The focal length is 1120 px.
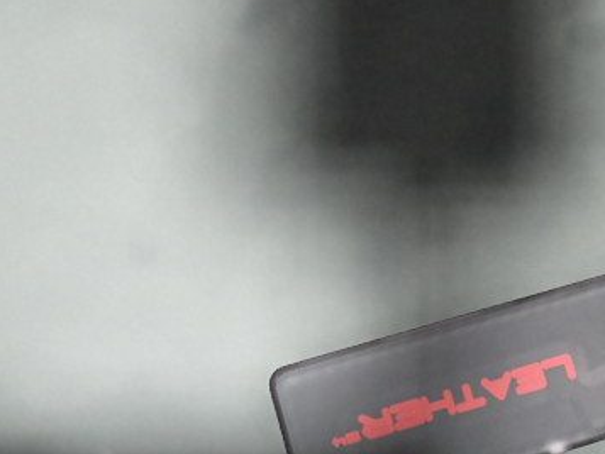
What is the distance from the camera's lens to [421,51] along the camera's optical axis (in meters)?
0.175

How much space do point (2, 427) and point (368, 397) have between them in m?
0.052

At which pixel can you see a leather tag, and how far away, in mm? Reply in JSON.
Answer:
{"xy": [426, 393], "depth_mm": 161}

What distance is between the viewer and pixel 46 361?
166mm

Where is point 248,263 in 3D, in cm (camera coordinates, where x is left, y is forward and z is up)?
(0.8, 16.9, -0.5)

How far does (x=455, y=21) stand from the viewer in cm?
17.6

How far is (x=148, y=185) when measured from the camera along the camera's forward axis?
6.74 inches

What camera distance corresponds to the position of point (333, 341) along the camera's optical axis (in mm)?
166

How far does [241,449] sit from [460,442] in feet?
0.104

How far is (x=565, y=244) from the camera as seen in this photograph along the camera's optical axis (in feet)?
0.555

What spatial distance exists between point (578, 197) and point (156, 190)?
2.52 inches

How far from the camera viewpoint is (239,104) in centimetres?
17.4

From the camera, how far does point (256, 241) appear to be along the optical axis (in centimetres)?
17.0

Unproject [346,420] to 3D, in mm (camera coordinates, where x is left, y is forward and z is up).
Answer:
(-6, 160, -28)
